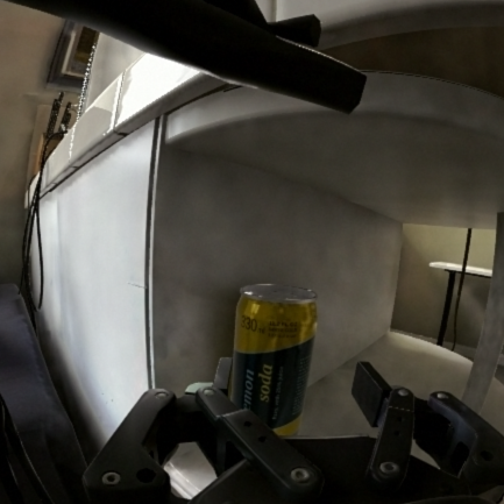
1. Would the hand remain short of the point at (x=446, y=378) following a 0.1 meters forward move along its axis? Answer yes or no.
yes
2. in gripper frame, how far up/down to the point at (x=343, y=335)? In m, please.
The up/down move of the end effector in its own frame that lines it up with the point at (x=343, y=335) is 0.058 meters down.
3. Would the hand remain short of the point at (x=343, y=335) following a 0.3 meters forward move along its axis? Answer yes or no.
no
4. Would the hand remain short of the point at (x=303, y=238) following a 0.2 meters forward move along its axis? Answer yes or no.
no
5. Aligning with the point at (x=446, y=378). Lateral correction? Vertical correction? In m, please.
Move 0.270 meters right and 0.118 meters down to align with the point at (x=446, y=378).
